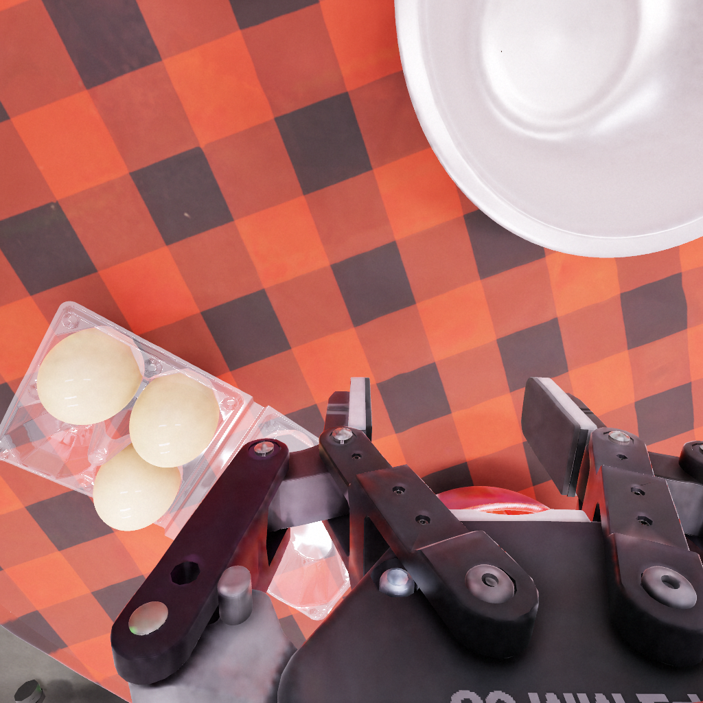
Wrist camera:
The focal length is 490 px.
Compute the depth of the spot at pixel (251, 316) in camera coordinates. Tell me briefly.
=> 11.3 inches or so.
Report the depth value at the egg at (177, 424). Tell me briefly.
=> Estimated at 9.4 inches.
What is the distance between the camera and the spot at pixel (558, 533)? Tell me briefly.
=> About 3.6 inches.
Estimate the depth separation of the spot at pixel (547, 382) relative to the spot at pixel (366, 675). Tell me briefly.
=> 3.6 inches farther.
